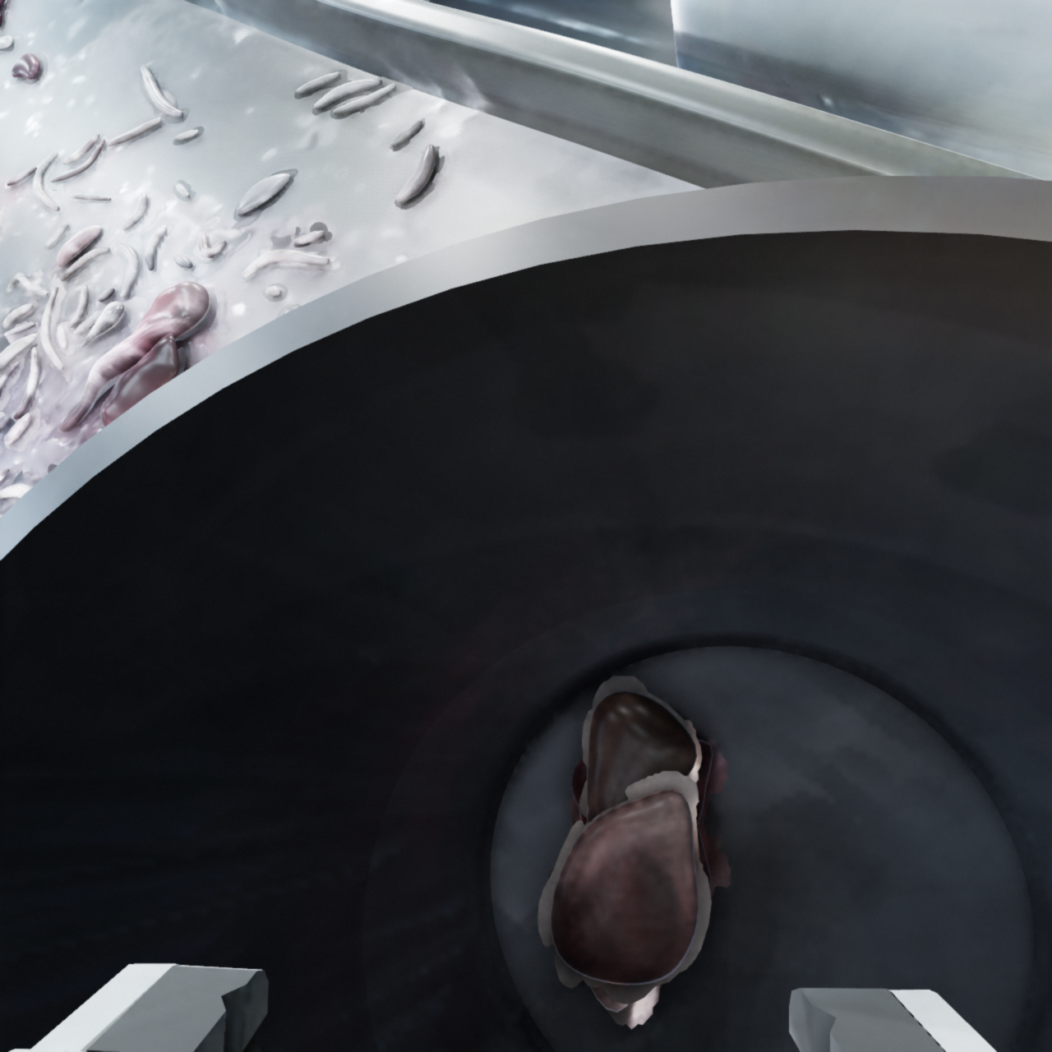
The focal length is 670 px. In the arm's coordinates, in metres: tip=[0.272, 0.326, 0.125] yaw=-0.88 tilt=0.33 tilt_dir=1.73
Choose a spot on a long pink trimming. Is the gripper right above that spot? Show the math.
Long pink trimming: at (190, 302)
Spot straight below the gripper: (670, 830)
Offset right in the picture ≈ -0.290 m
Offset up in the picture ≈ 0.280 m
Picture right, in the arm's axes = (cos(yaw), sin(yaw)) = (cos(-0.88), sin(-0.88)) = (0.637, -0.771)
Picture up, in the arm's axes = (-sin(yaw), cos(yaw)) = (0.771, 0.637)
Move = offset right · picture right + offset up · picture up = -0.290 · (0.637, -0.771) + 0.280 · (0.771, 0.637) = (0.031, 0.402) m
New position = tip + move = (0.272, 0.326) + (0.031, 0.402) = (0.303, 0.728) m
Distance to move = √(0.031² + 0.402²) = 0.403 m
Lined up (within 0.02 m)? 0.403 ≥ 0.02, so no
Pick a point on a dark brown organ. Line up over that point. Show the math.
Dark brown organ: at (621, 758)
Spot straight below the gripper: (670, 830)
Offset right in the picture ≈ -0.018 m
Offset up in the picture ≈ 0.022 m
Picture right, in the arm's axes = (cos(yaw), sin(yaw)) = (cos(-0.88), sin(-0.88)) = (0.637, -0.771)
Picture up, in the arm's axes = (-sin(yaw), cos(yaw)) = (0.771, 0.637)
Move = offset right · picture right + offset up · picture up = -0.018 · (0.637, -0.771) + 0.022 · (0.771, 0.637) = (0.005, 0.028) m
New position = tip + move = (0.272, 0.326) + (0.005, 0.028) = (0.277, 0.354) m
Distance to move = √(0.005² + 0.028²) = 0.028 m
Lined up to begin with (within 0.02 m)? 0.028 ≥ 0.02, so no
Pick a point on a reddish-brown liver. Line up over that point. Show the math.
Reddish-brown liver: at (628, 905)
Spot straight below the gripper: (670, 830)
Offset right in the picture ≈ -0.013 m
Offset up in the picture ≈ -0.023 m
Picture right, in the arm's axes = (cos(yaw), sin(yaw)) = (cos(-0.88), sin(-0.88)) = (0.637, -0.771)
Picture up, in the arm's axes = (-sin(yaw), cos(yaw)) = (0.771, 0.637)
Move = offset right · picture right + offset up · picture up = -0.013 · (0.637, -0.771) + (-0.023) · (0.771, 0.637) = (-0.026, -0.005) m
New position = tip + move = (0.272, 0.326) + (-0.026, -0.005) = (0.246, 0.321) m
Distance to move = √((-0.026)² + (-0.005)²) = 0.026 m
Lined up to begin with (within 0.02 m)? 0.026 ≥ 0.02, so no
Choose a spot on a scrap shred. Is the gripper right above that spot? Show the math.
Scrap shred: at (423, 177)
Spot straight below the gripper: (670, 830)
Offset right in the picture ≈ -0.138 m
Offset up in the picture ≈ 0.344 m
Picture right, in the arm's axes = (cos(yaw), sin(yaw)) = (cos(-0.88), sin(-0.88)) = (0.637, -0.771)
Picture up, in the arm's axes = (-sin(yaw), cos(yaw)) = (0.771, 0.637)
Move = offset right · picture right + offset up · picture up = -0.138 · (0.637, -0.771) + 0.344 · (0.771, 0.637) = (0.177, 0.326) m
New position = tip + move = (0.272, 0.326) + (0.177, 0.326) = (0.449, 0.652) m
Distance to move = √(0.177² + 0.326²) = 0.371 m
Lined up (within 0.02 m)? 0.371 ≥ 0.02, so no
